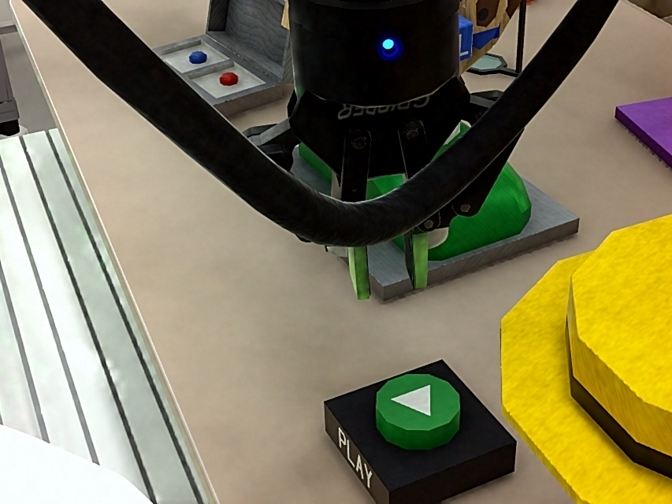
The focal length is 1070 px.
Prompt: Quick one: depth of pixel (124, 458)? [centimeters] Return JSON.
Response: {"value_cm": 79.6}

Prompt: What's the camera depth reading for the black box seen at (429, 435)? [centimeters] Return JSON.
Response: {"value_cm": 55.0}

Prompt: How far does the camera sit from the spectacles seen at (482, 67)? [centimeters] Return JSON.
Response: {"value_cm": 99.2}

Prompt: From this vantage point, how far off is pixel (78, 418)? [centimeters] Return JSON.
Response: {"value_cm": 83.5}

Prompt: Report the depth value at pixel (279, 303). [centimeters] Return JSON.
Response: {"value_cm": 70.7}

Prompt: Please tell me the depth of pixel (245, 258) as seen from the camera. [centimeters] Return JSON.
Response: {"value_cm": 75.2}

